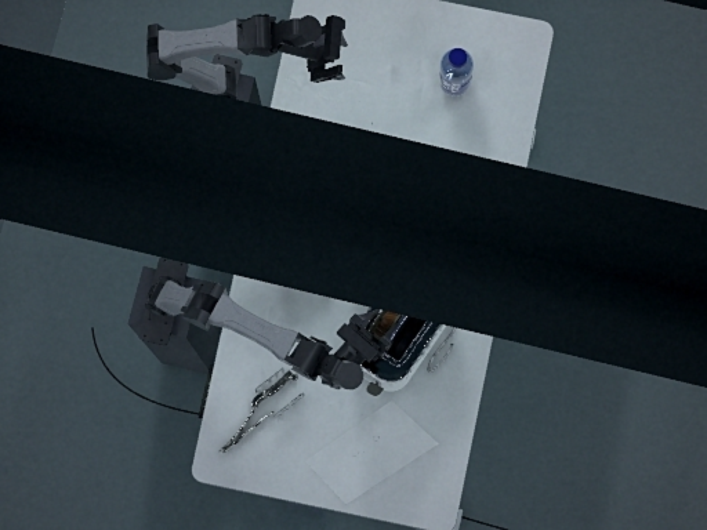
Let me know whether the white paper sheet exceeds 0.3 m in width.

Nope

Let me know the depth of the blue drink bottle. [m]

4.33 m

For this image, determine the depth of the silver metal utensil at pixel (x=260, y=399). [m]

4.33 m

Give me the range from the camera to the white paper sheet. [m]

4.33 m

